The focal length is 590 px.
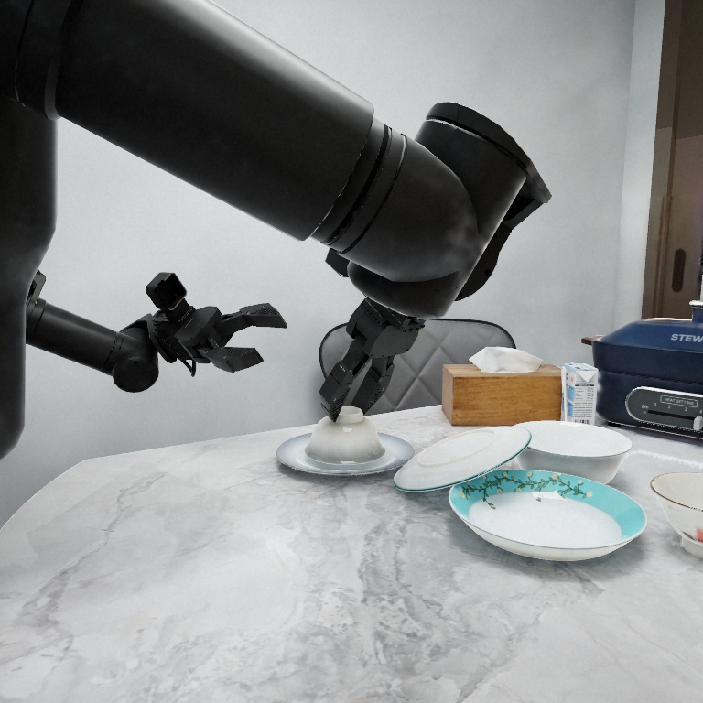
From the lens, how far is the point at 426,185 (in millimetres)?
316

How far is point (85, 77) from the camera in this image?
10.33 inches

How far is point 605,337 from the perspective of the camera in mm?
1052

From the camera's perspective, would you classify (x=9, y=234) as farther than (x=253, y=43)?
Yes

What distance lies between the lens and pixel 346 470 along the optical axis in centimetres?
82.5

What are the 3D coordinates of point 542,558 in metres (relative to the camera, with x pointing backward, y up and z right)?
(-0.578, -0.201, 0.185)

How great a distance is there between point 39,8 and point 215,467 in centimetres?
68.6

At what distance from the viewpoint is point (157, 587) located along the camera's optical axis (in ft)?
1.79

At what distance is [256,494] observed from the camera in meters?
0.76

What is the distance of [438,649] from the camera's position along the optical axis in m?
0.46

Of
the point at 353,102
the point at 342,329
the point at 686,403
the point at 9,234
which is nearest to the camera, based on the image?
the point at 353,102

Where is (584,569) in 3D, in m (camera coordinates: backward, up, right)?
(-0.574, -0.211, 0.225)

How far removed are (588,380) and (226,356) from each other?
0.59 metres

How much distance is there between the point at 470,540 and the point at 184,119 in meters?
0.52

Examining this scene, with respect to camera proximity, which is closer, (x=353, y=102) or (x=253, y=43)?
(x=253, y=43)

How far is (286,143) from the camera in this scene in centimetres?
28.5

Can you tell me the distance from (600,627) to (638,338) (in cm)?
64.0
